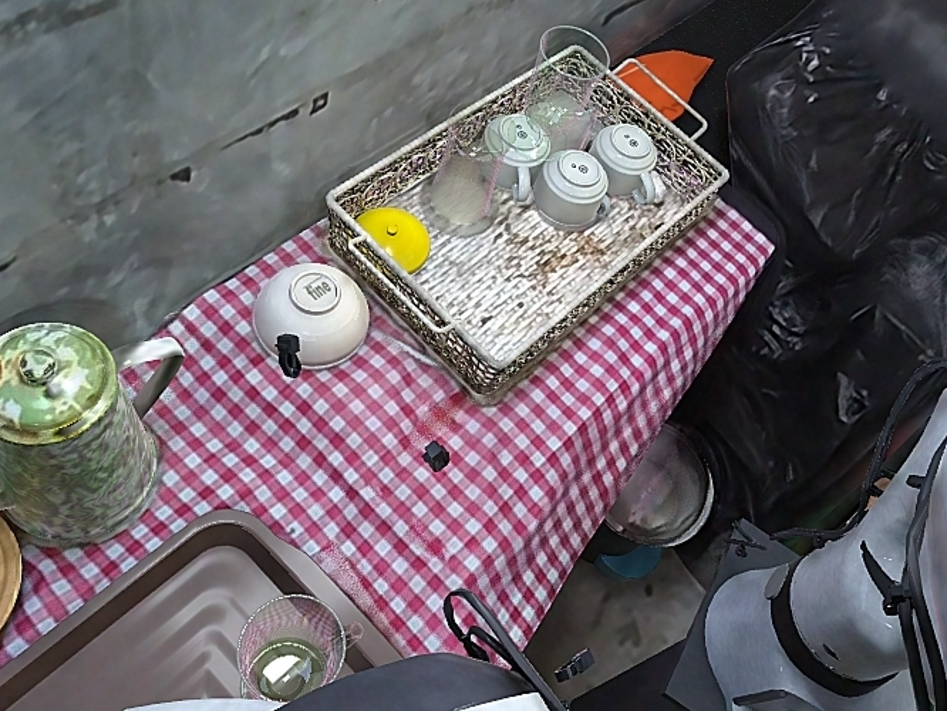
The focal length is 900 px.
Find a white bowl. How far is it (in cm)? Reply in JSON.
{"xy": [324, 303], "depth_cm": 86.3}
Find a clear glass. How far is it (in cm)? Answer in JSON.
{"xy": [542, 137], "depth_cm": 100.8}
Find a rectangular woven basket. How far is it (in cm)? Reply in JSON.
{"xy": [533, 260], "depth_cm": 101.0}
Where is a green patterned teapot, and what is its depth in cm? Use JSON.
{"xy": [94, 482], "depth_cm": 70.3}
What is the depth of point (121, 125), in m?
0.639
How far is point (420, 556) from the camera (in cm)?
81.8
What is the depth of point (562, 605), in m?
1.573
